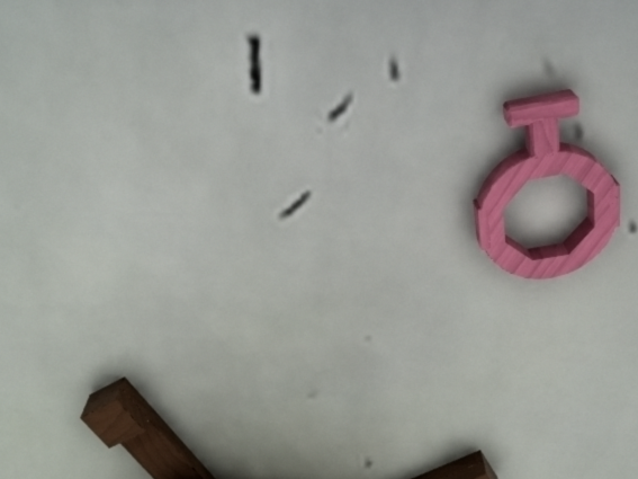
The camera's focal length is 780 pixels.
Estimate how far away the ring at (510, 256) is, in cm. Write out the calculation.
True size ≈ 4.9 cm
Opposite edges: (526, 96), (560, 276)
Size in pixels = √((560 − 526)² + (276 − 96)²) = 183 px
Depth = focal length × true size ÷ size in pixels = 780 × 4.9 ÷ 183 = 20.9 cm
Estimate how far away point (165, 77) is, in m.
0.191
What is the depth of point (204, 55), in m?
0.188
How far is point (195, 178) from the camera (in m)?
0.205
